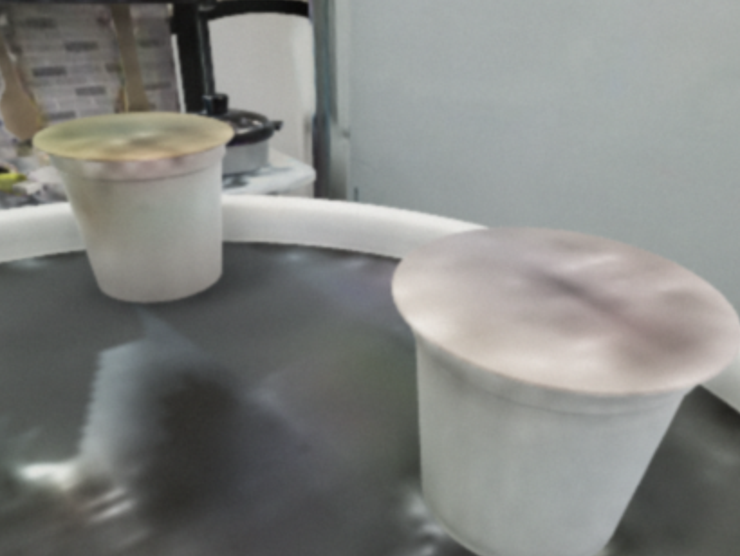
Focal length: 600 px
> How far are pixel 352,83 and the white cup seen at 147,244 from each other? Tell me briefly.
About 108.1 centimetres, straight-line.
> Depth of the white cup seen at 147,244 from the viewer? Tell me briefly.
Roughly 16.2 centimetres.
> Give me the range from the camera to pixel 170,490. Tell me briefly.
It's 10.9 centimetres away.
> What depth does the camera see pixel 407,35 at? Tell me briefly.
107.2 centimetres from the camera.
> Is pixel 434,385 at less than 20 centimetres from the camera? Reply YES or NO.
YES
